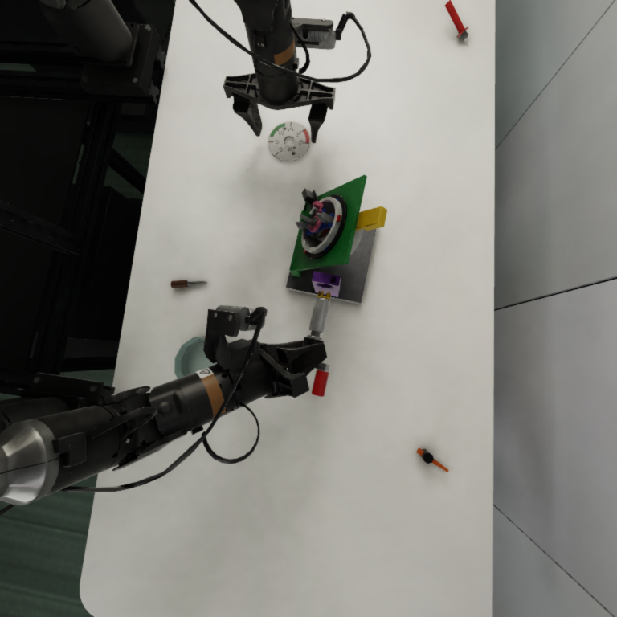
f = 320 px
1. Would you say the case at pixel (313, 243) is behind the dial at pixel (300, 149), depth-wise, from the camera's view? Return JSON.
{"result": false}
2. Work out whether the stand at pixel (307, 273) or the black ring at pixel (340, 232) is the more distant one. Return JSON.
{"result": "stand"}
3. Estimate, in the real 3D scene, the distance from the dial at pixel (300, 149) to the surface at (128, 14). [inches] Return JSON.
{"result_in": 32.8}
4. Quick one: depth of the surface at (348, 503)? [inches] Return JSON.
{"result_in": 18.7}
